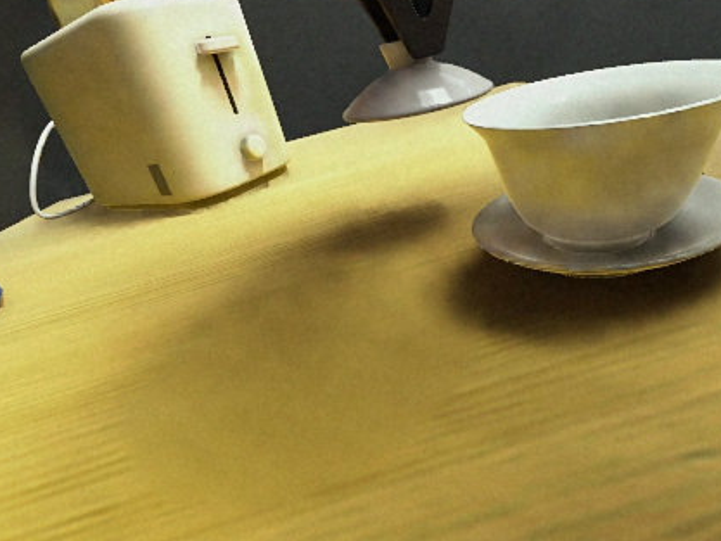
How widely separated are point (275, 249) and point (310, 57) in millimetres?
874

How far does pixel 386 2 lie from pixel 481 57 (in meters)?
0.986

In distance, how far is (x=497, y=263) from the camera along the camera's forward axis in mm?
177

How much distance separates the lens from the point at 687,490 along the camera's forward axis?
79 mm

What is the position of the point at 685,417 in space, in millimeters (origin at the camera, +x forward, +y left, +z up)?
(92, -72, -32)

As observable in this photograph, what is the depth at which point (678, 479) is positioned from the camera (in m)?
0.082

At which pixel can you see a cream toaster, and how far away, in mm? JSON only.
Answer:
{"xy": [175, 135], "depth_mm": 377}

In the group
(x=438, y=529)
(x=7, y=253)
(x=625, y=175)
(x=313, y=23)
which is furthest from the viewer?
(x=313, y=23)

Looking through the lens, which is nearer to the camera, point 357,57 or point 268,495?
point 268,495

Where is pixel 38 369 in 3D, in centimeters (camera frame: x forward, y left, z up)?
(20.3, 13.6, -4.2)

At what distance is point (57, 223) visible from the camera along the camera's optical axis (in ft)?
1.724

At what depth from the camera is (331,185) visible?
1.208ft

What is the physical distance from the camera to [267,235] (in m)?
0.289

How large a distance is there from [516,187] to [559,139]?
0.030 m

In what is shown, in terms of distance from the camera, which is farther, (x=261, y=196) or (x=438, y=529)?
(x=261, y=196)

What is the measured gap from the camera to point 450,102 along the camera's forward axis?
0.597 ft

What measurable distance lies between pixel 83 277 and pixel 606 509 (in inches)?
12.82

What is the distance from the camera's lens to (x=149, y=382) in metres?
0.168

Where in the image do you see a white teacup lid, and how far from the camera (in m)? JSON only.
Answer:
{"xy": [443, 82], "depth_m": 0.188}
